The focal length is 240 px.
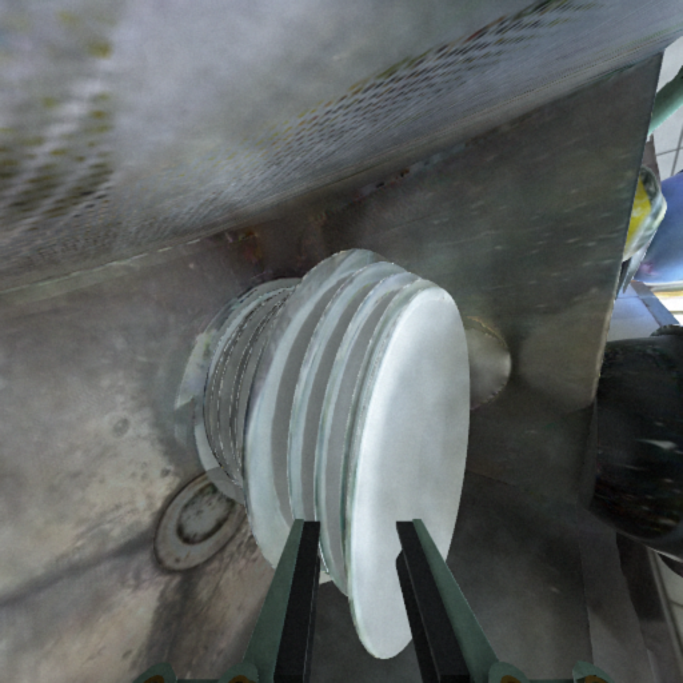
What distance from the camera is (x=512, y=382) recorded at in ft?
1.01

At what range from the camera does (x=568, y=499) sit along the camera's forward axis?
359 millimetres

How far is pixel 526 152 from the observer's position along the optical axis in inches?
7.82

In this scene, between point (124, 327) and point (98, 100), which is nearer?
point (98, 100)

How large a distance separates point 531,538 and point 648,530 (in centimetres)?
13.9

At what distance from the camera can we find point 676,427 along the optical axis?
0.730 feet

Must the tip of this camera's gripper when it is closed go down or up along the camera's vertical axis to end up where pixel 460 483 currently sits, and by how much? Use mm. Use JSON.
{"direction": "down", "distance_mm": 80}

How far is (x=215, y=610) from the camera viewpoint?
0.843 feet

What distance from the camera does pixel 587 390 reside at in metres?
0.27

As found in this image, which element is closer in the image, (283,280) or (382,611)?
(382,611)

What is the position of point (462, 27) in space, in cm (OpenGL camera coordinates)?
(2.7, 7.1, -5.4)

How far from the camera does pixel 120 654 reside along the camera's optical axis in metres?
0.20

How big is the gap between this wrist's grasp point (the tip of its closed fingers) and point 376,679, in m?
0.35

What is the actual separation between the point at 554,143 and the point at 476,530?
0.48m

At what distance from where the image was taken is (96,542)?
0.18m

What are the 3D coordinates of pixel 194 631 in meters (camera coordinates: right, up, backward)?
(-0.148, -0.292, -0.241)

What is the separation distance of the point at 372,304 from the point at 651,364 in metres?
0.33

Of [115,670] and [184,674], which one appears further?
[184,674]

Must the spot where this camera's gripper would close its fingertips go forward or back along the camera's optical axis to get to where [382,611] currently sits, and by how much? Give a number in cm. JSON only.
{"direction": "forward", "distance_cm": 3.3}

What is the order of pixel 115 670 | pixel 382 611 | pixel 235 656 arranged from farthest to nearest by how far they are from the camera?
pixel 235 656, pixel 115 670, pixel 382 611

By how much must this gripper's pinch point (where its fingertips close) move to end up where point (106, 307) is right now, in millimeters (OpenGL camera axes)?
(-186, 118, -71)

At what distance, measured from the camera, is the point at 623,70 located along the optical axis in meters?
0.16

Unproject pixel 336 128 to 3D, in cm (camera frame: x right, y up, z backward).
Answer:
(-0.2, 7.6, -8.5)

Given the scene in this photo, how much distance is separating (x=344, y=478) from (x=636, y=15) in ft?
0.68

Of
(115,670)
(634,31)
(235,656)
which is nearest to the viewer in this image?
(634,31)

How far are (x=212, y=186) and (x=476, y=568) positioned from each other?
50.7 centimetres

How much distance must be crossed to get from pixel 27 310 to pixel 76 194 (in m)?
0.16
